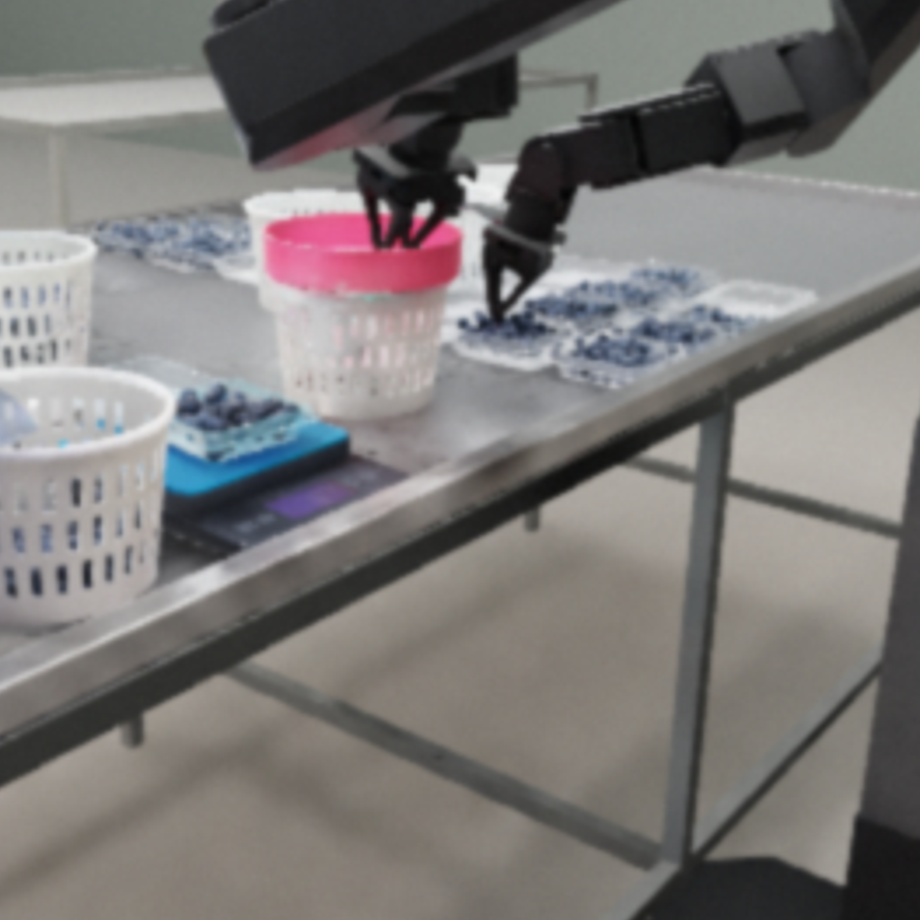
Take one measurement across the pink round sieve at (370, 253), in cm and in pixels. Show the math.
Real size ~ 18.3 cm
Edges: (262, 253), (461, 253)
Size in pixels = 461 - 262 = 199 px
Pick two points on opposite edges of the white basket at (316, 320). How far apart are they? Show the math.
Real size ~ 14.7 cm
Edges: (280, 346), (437, 353)
Size in pixels = sqrt((437 - 280)**2 + (353 - 346)**2) = 157 px
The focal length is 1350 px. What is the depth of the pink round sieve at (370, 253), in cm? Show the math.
Depth = focal length * real size / size in pixels = 1350 * 18.3 / 199 = 124.1 cm
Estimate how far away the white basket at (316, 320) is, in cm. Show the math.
Depth = focal length * real size / size in pixels = 1350 * 14.7 / 157 = 126.4 cm
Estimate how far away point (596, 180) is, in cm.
135.4
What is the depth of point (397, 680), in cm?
248.9
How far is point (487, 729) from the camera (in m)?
2.339
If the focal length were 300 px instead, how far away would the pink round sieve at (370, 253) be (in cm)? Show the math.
Depth = focal length * real size / size in pixels = 300 * 18.3 / 199 = 27.6 cm
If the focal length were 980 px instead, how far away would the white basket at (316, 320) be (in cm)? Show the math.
Depth = focal length * real size / size in pixels = 980 * 14.7 / 157 = 91.8 cm
